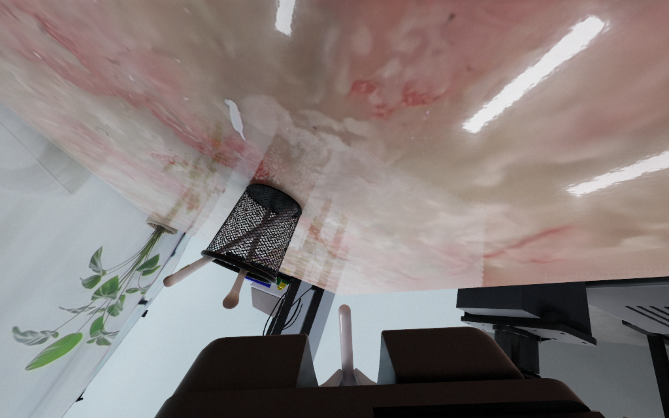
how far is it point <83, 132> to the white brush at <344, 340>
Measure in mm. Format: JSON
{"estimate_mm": 441}
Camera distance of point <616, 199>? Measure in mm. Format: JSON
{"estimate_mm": 139}
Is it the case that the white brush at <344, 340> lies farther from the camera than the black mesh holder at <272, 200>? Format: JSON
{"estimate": false}
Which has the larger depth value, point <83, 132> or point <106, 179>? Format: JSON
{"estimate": "point <106, 179>"}
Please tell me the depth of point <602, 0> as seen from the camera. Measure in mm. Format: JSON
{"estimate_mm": 77}
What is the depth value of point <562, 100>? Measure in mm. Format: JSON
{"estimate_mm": 105}
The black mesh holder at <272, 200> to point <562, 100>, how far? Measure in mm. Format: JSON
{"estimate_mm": 274}
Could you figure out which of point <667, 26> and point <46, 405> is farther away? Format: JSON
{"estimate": "point <46, 405>"}
